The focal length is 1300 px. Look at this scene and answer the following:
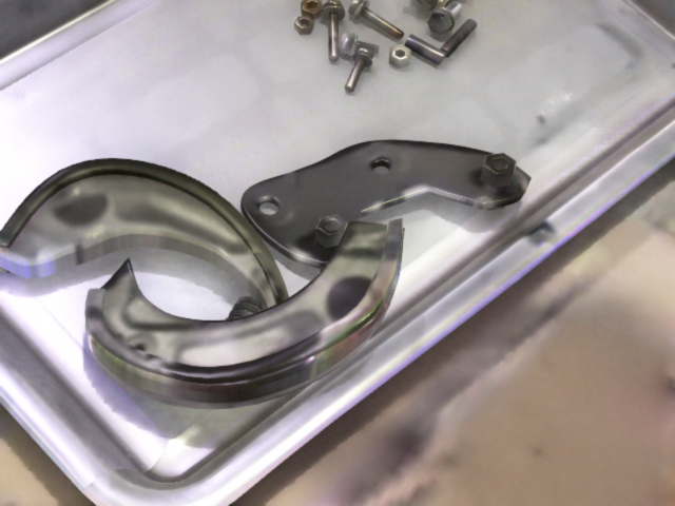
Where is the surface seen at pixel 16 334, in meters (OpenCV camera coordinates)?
(-0.103, 0.026, 0.416)

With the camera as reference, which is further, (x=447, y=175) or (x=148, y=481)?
(x=447, y=175)

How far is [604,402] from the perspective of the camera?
16.69 inches

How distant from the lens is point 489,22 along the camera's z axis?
0.51m

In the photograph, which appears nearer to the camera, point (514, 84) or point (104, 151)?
point (104, 151)

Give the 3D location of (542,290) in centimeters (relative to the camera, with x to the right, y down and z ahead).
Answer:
(7.0, 1.3, 44.5)

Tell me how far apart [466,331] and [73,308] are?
130 millimetres

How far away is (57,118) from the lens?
1.522ft

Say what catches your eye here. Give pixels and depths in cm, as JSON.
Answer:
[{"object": "dark grey metal plate", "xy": [445, 174], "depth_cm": 45.2}, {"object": "tiny screw", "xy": [332, 12], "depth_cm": 49.4}, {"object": "short thick metal pin", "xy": [424, 51], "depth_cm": 48.9}, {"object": "stubby flange bolt", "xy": [439, 26], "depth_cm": 49.4}, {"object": "tiny nut", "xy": [394, 58], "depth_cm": 48.7}, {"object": "brake shoe assembly", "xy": [328, 323], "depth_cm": 38.4}]

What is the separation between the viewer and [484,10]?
1.670 feet

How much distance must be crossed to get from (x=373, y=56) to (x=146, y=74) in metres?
0.09

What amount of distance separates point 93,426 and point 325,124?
0.14 m

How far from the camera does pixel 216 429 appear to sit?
405 millimetres

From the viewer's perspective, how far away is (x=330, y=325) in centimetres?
38.0

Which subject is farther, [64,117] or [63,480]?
[64,117]

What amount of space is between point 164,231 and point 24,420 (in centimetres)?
7.6

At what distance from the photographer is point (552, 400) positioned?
423 mm

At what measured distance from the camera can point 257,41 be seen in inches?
19.33
